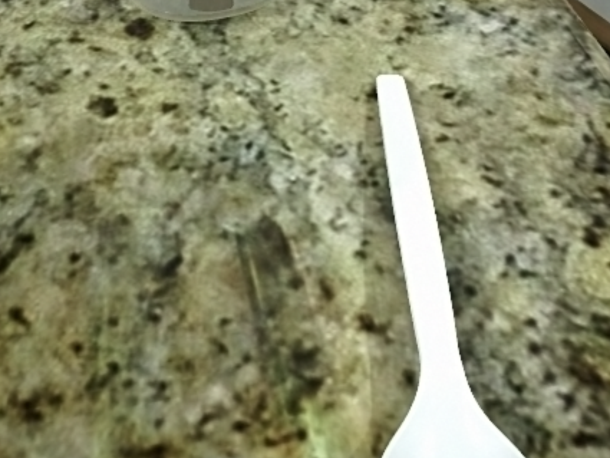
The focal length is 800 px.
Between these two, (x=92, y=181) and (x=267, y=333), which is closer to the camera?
(x=267, y=333)

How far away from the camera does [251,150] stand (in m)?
0.241

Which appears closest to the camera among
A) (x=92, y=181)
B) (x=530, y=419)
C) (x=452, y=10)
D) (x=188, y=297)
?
(x=530, y=419)

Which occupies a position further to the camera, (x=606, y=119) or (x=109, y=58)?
(x=109, y=58)

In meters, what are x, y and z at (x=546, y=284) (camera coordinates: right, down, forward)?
(0.062, 0.014, 0.209)

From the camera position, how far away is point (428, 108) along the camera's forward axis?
0.253 meters

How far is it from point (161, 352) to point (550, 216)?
11.2 centimetres

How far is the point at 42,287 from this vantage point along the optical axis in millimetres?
208

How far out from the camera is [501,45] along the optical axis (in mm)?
274

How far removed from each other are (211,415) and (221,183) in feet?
0.244

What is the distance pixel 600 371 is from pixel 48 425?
0.429 ft

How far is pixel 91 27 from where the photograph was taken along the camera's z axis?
282 millimetres

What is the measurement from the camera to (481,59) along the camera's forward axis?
269mm

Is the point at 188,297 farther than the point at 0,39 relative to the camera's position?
No

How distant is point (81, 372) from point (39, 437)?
1.8 cm

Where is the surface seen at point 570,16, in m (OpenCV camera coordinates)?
(0.093, -0.074, 0.285)

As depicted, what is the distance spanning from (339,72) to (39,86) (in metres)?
0.099

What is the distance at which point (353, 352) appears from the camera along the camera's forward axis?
0.196m

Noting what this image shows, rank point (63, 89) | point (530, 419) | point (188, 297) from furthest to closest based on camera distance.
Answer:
point (63, 89), point (188, 297), point (530, 419)

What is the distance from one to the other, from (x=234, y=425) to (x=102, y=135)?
108 mm

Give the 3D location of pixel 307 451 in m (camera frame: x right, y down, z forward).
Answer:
(0.001, 0.050, 0.179)

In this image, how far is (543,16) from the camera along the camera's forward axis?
284mm

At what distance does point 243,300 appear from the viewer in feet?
0.674
